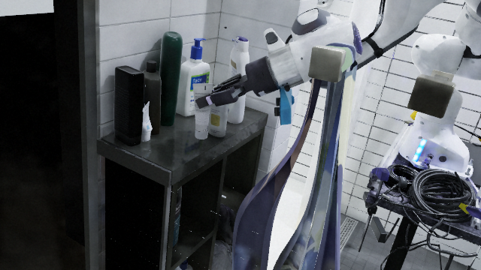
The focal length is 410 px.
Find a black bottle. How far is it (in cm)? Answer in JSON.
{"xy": [127, 83], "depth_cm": 86.2}
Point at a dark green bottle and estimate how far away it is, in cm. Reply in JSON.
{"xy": [169, 89], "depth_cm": 98.9}
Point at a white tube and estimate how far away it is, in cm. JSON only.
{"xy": [203, 124], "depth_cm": 91.0}
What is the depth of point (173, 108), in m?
1.020
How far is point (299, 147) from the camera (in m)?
0.753
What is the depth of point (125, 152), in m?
0.894
